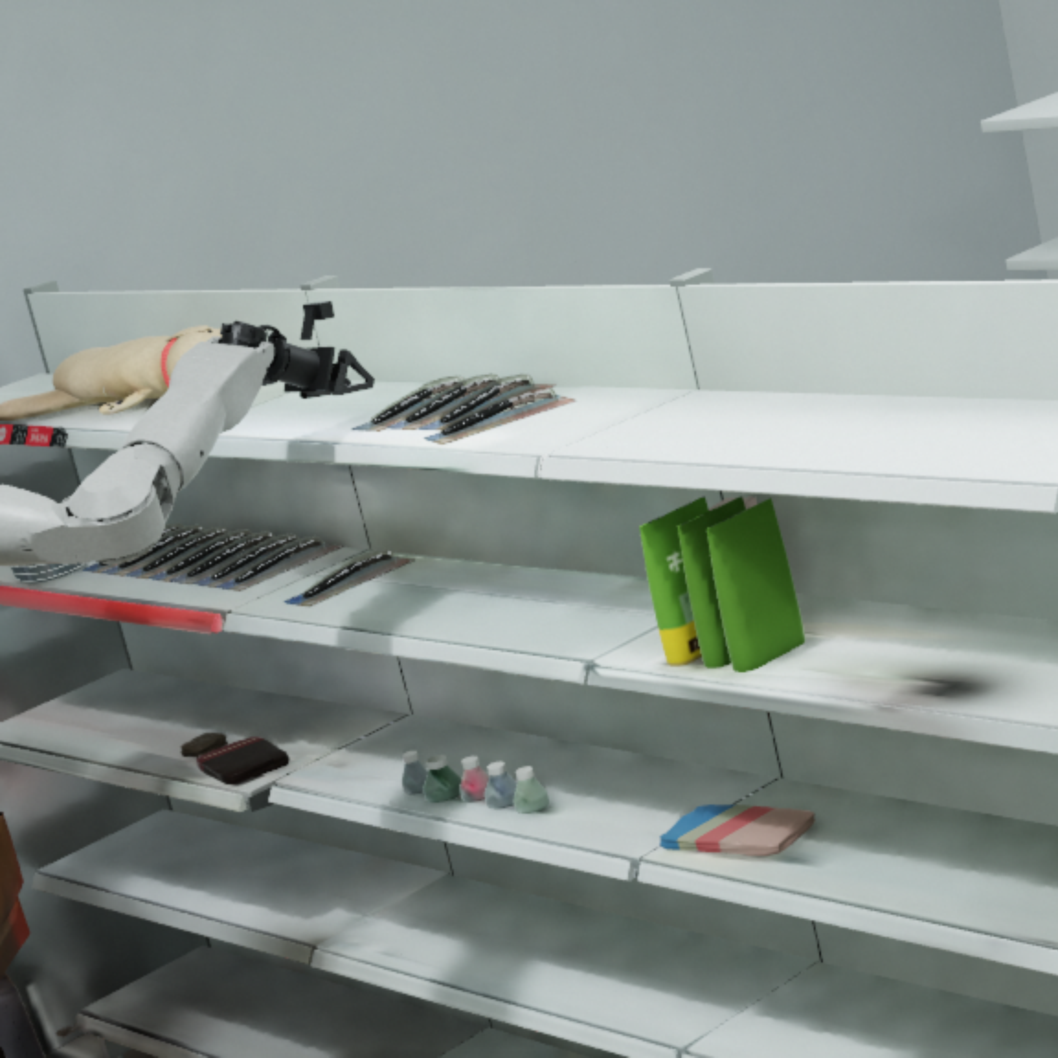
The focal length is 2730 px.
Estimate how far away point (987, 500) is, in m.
3.10
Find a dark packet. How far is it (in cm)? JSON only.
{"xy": [261, 761], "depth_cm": 453.8}
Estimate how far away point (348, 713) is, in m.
4.75
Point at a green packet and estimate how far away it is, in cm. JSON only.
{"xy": [754, 561], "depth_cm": 358.1}
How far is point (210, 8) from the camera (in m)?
5.62
